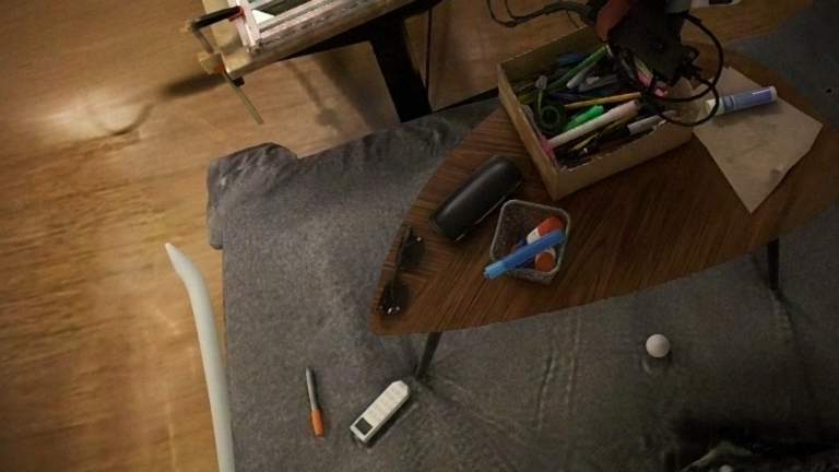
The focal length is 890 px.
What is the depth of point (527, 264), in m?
1.334
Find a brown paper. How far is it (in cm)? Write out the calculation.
Position in the image: (739, 146)
Edge pixels: (721, 170), (803, 112)
Size in the image = sqrt((803 - 721)**2 + (170 - 112)**2) = 100 px
Physical size ~ 15.6 cm
Depth = focal length * physical size / size in the image = 890 * 15.6 / 100 = 138.8 cm
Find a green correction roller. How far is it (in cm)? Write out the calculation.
Position in the image: (544, 107)
Edge pixels: (550, 95), (550, 133)
Size in the image = 133 - 95 = 38 px
Physical size ~ 5.7 cm
Depth = focal length * physical size / size in the image = 890 * 5.7 / 38 = 133.5 cm
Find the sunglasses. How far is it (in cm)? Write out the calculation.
Position in the image: (400, 294)
Edge pixels: (387, 314), (416, 235)
Size in the image = sqrt((416 - 387)**2 + (314 - 235)**2) = 84 px
Physical size ~ 13.2 cm
Depth = focal length * physical size / size in the image = 890 * 13.2 / 84 = 139.9 cm
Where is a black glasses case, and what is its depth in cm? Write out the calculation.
Position in the image: (476, 200)
Edge pixels: (437, 232), (514, 162)
Size in the image = sqrt((514 - 437)**2 + (232 - 162)**2) = 104 px
Physical size ~ 16.0 cm
Depth = focal length * physical size / size in the image = 890 * 16.0 / 104 = 136.9 cm
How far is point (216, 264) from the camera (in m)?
2.433
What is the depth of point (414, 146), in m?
1.964
